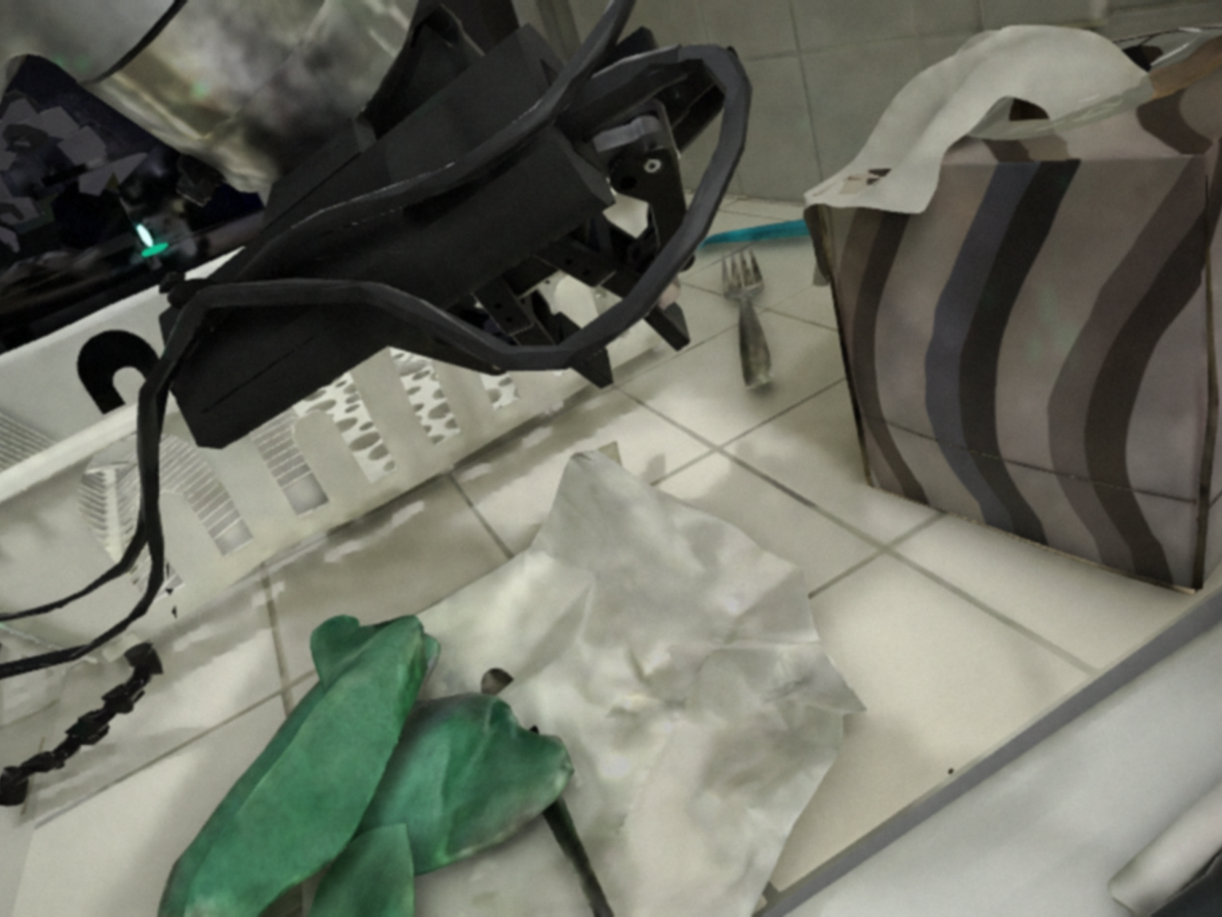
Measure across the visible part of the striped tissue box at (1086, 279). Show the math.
True size ≈ 15.7 cm
Endpoints: (1086, 30), (1086, 565)
Size in the image = 565 - 30 = 535 px
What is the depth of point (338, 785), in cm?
22.6
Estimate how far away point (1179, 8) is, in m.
0.360
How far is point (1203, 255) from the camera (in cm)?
19.2
